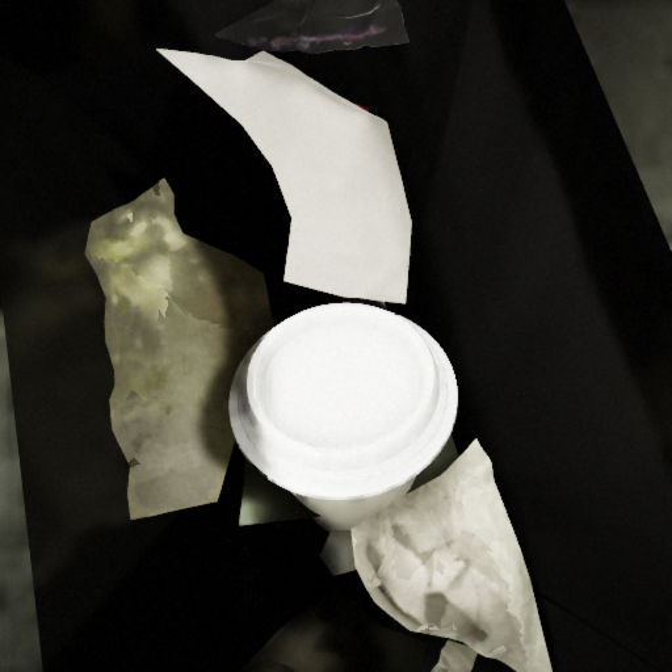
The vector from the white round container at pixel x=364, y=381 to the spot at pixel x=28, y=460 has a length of 125 mm.
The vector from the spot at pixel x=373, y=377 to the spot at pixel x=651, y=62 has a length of 135 mm.
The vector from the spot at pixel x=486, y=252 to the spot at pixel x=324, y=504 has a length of 194 mm.
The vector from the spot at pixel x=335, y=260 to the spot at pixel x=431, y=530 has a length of 121 mm.
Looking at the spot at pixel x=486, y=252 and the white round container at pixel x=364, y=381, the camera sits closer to the white round container at pixel x=364, y=381.
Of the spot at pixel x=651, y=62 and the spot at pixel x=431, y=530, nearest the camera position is the spot at pixel x=651, y=62.
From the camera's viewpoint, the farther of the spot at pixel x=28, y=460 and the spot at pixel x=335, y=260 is the spot at pixel x=335, y=260.
